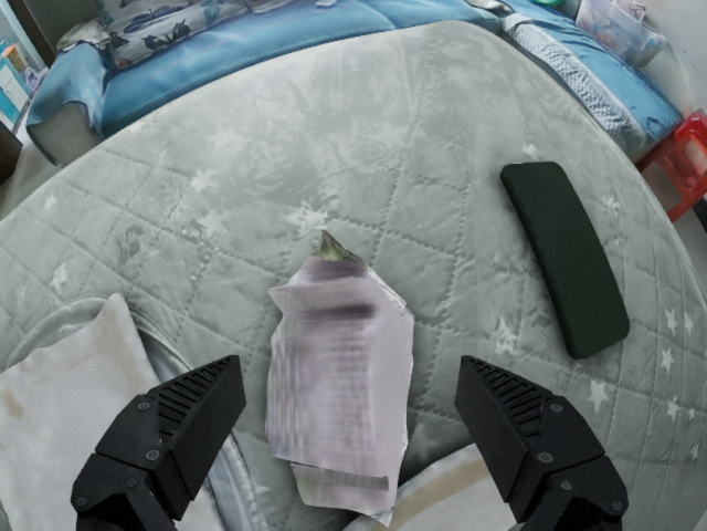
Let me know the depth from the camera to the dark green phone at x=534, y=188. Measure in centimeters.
About 21.2 centimeters.

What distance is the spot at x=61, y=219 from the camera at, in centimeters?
22.0 centimeters or so.

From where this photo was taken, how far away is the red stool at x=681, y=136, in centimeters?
74.9 centimeters.

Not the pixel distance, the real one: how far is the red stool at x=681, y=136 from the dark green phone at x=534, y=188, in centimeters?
Just about 147.4 centimeters.

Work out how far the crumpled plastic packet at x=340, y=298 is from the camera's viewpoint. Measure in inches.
5.7 inches, roughly.

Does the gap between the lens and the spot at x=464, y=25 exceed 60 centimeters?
no

